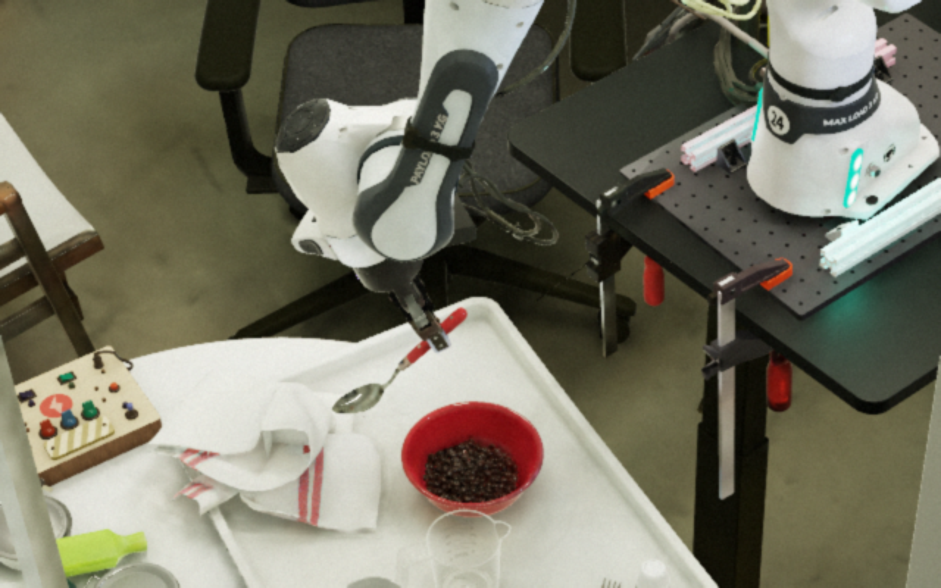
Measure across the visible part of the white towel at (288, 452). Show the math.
Real span ≈ 26.4 cm
Endpoints: (155, 436), (382, 464)
Span in pixels = sqrt((382 - 155)^2 + (464 - 436)^2) = 229 px
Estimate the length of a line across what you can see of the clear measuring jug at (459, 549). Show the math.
Real span ≈ 11.4 cm
Endpoints: (399, 549), (499, 549)
Span in pixels = 499 - 399 = 100 px
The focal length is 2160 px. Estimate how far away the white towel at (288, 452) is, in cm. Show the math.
Distance = focal length * real span / span in pixels = 2160 * 26.4 / 229 = 249.0 cm
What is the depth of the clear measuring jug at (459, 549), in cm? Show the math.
Distance = focal length * real span / span in pixels = 2160 * 11.4 / 100 = 246.2 cm
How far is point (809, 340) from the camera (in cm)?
229.6
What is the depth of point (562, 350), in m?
3.697
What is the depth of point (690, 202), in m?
2.449
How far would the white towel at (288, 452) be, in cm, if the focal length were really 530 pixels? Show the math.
Distance = focal length * real span / span in pixels = 530 * 26.4 / 229 = 61.1 cm
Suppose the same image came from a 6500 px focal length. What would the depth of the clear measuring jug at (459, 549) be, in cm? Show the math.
Distance = focal length * real span / span in pixels = 6500 * 11.4 / 100 = 741.0 cm
